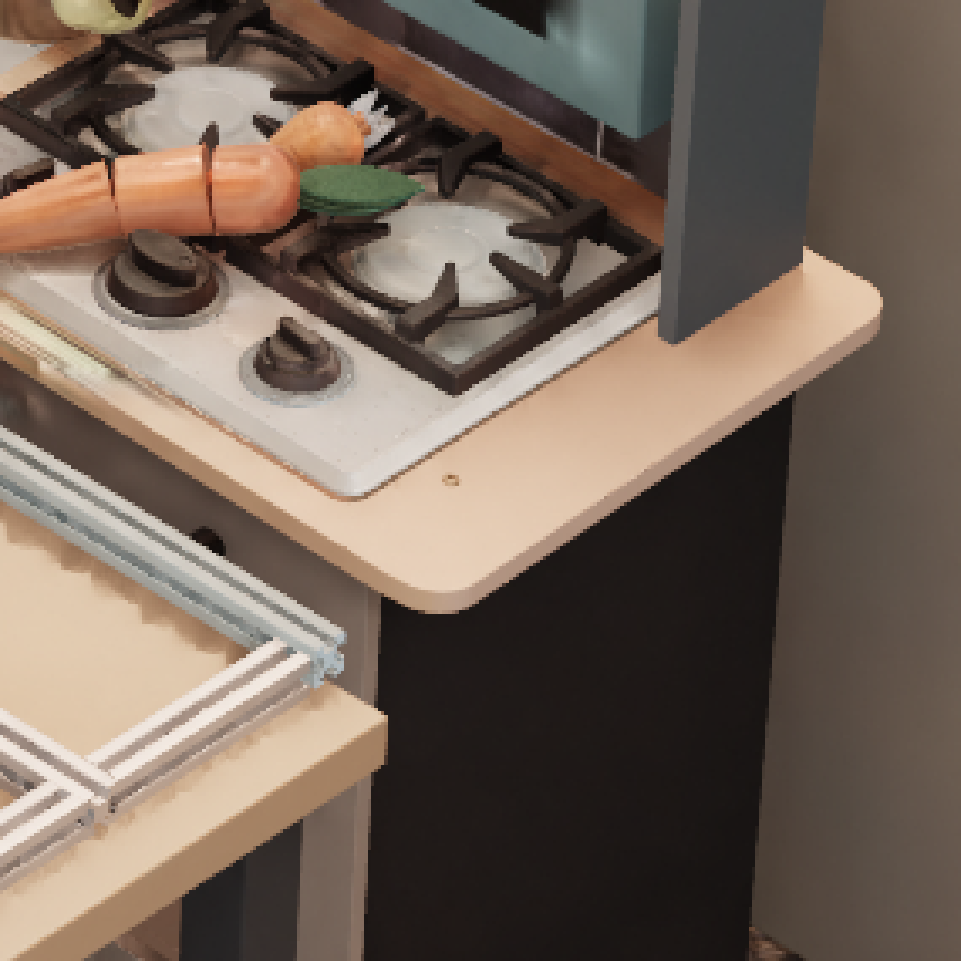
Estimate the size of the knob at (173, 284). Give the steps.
True span ~ 4.7 cm
Opposite edges: (116, 256), (210, 303)
Span in pixels = sqrt((210 - 116)**2 + (303 - 256)**2) = 105 px
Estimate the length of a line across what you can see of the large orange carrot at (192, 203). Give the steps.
True span ~ 3.7 cm
Opposite edges: (187, 148), (195, 235)
Span in pixels = sqrt((195 - 187)**2 + (235 - 148)**2) = 87 px
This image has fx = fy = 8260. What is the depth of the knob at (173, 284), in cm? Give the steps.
Depth = focal length * true span / span in pixels = 8260 * 4.7 / 105 = 369.7 cm
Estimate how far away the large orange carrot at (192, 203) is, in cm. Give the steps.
Depth = focal length * true span / span in pixels = 8260 * 3.7 / 87 = 351.3 cm
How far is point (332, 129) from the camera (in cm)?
351.5
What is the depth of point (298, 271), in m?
3.495
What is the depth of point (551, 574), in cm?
350.2
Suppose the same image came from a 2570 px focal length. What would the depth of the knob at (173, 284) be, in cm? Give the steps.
Depth = focal length * true span / span in pixels = 2570 * 4.7 / 105 = 115.0 cm
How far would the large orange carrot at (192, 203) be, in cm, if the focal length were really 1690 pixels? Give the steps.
Depth = focal length * true span / span in pixels = 1690 * 3.7 / 87 = 71.9 cm
